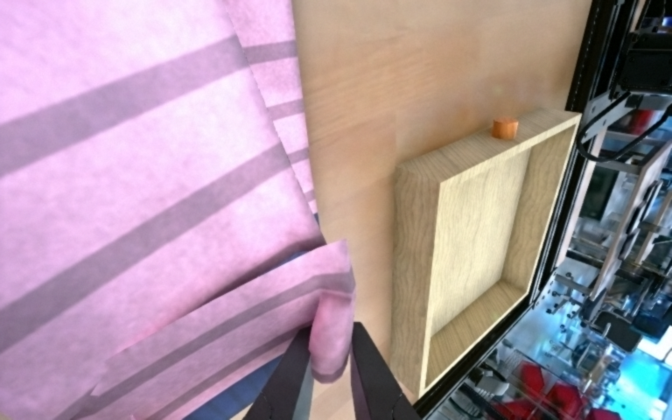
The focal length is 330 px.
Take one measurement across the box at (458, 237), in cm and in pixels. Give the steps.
Actual span ≈ 26.9 cm
Edges: (412, 393), (494, 119)
Span in the image = sqrt((494 - 412)^2 + (393 - 119)^2) = 286 px
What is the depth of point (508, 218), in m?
0.393
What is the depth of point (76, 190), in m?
0.062
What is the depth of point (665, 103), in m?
0.437
